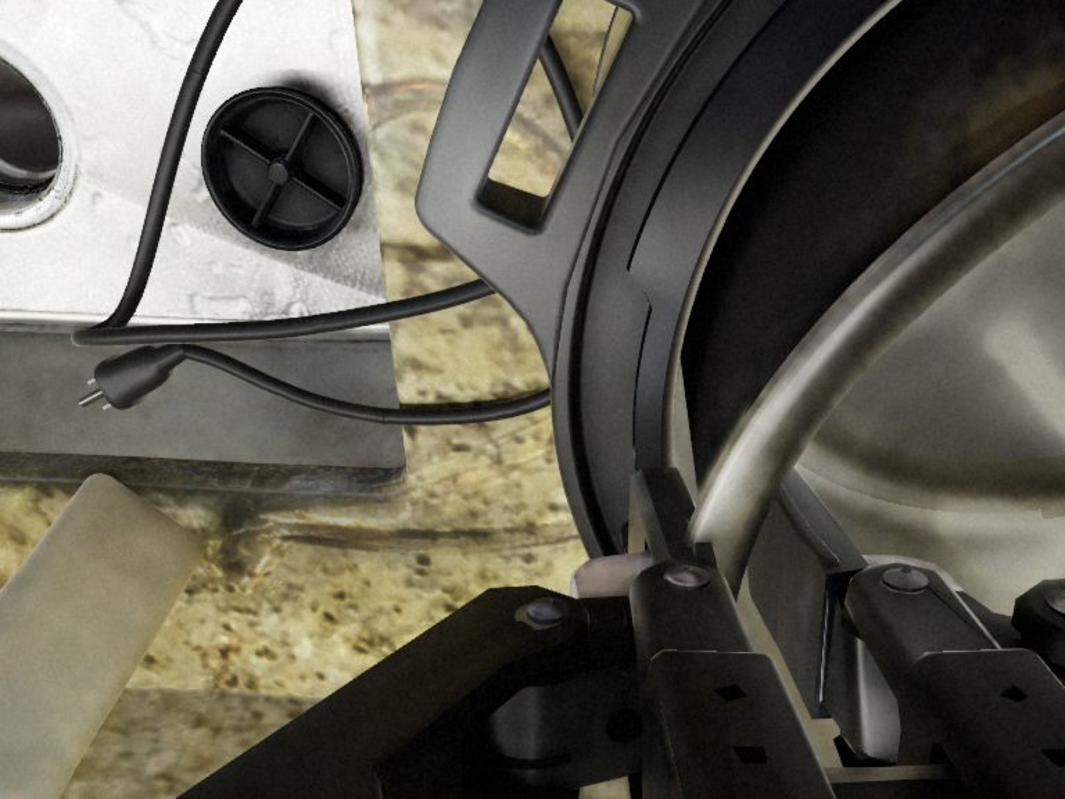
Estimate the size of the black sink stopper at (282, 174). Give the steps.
Physical span ≈ 8.5 cm
Opposite edges: (282, 86), (282, 251)
Span in pixels = 251 − 86 = 165 px
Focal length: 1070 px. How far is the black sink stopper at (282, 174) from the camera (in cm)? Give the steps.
Distance from the camera = focal length × physical span / span in pixels = 1070 × 8.5 / 165 = 55.1 cm
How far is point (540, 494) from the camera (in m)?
0.454
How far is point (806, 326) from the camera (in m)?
0.143
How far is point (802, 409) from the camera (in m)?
0.127
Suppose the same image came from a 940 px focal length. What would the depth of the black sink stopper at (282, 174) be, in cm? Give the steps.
Distance from the camera = focal length × physical span / span in pixels = 940 × 8.5 / 165 = 48.4 cm
